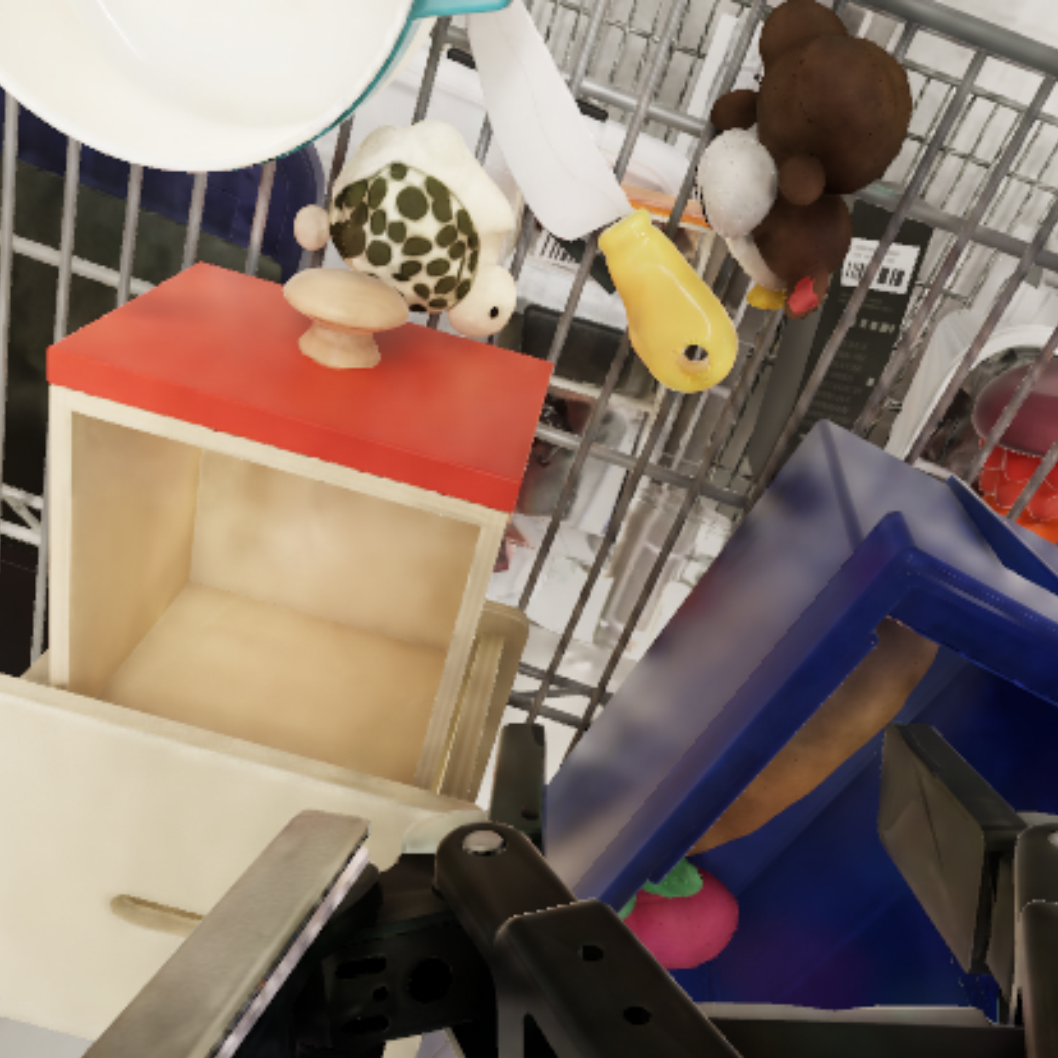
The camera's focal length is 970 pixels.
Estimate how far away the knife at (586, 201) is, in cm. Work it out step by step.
Real span ≈ 2.4 cm
Edges: (546, 228), (618, 181)
Span in the image = √((618 − 546)² + (228 − 181)²) = 86 px
Distance from the camera = focal length × real span ÷ span in the image = 970 × 2.4 ÷ 86 = 27.1 cm
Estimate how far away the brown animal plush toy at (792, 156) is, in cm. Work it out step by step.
Real span ≈ 6.0 cm
Edges: (737, 262), (856, 36)
Span in the image = √((856 − 737)² + (262 − 36)²) = 255 px
Distance from the camera = focal length × real span ÷ span in the image = 970 × 6.0 ÷ 255 = 22.8 cm
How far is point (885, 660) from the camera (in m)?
0.277
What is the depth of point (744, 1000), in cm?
37.6
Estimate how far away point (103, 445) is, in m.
0.253
